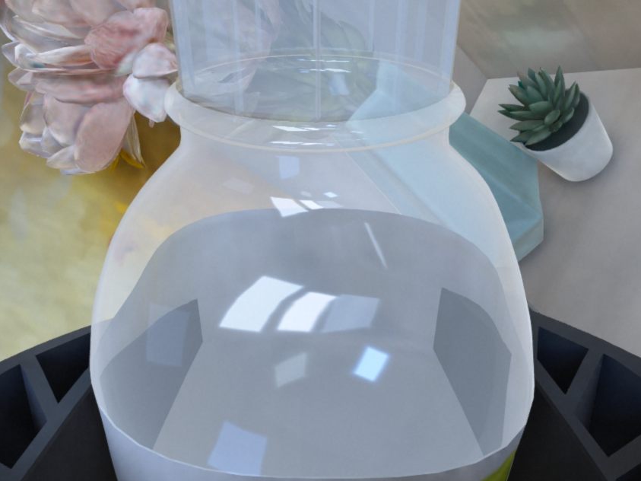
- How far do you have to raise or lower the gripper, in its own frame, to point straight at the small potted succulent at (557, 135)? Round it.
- 2 centimeters down.
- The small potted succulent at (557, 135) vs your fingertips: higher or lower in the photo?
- Higher.
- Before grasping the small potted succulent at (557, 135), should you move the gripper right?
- Yep.
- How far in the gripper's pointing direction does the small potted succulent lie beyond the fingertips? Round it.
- ~32 centimeters.
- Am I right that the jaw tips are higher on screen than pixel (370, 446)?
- Yep.
